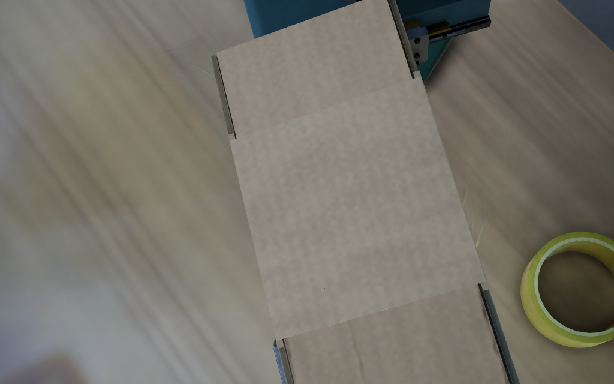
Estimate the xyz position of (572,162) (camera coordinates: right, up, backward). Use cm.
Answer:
(24.2, 2.7, -68.6)

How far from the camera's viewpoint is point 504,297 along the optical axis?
658 mm

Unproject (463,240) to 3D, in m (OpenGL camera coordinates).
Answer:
(0.068, -0.021, -0.325)

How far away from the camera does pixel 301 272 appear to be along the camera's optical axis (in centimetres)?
34.0

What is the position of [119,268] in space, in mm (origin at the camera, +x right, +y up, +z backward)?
(-176, -72, -708)

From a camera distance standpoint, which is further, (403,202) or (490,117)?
(490,117)

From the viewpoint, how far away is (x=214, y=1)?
2.559 ft

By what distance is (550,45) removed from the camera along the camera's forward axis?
28.40 inches

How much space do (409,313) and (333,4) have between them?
232mm

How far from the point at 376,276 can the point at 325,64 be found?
105 mm

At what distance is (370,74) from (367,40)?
0.017m

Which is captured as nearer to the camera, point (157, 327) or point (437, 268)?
point (437, 268)

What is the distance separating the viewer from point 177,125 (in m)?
0.744

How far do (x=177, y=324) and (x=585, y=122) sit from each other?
0.419m

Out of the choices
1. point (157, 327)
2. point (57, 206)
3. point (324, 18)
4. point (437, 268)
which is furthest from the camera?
point (57, 206)

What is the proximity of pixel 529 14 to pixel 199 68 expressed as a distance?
1.081ft

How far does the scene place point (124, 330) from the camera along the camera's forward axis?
2.264 ft

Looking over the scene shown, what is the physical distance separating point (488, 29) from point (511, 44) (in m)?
0.026

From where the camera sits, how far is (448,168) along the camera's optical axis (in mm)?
334

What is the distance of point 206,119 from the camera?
2.434 ft

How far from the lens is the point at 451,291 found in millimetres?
322

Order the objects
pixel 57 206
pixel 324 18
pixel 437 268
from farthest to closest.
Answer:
pixel 57 206
pixel 324 18
pixel 437 268
